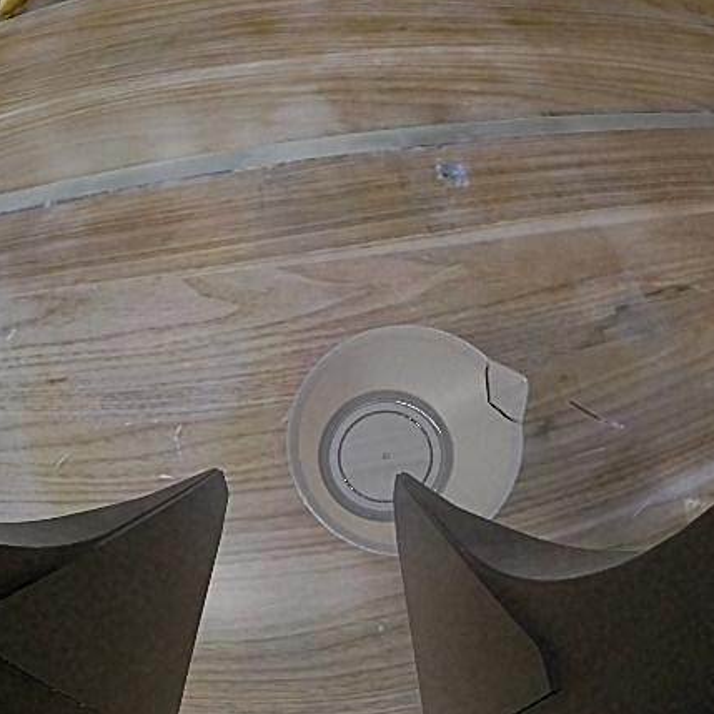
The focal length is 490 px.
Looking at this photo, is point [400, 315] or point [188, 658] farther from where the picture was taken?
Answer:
The more distant is point [400, 315].
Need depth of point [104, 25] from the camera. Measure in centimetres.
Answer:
33.6cm, roughly.
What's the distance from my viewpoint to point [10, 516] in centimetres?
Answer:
Around 23.1cm.
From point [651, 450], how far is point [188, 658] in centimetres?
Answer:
It's about 25.6cm.
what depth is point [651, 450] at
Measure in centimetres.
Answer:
Approximately 24.9cm.
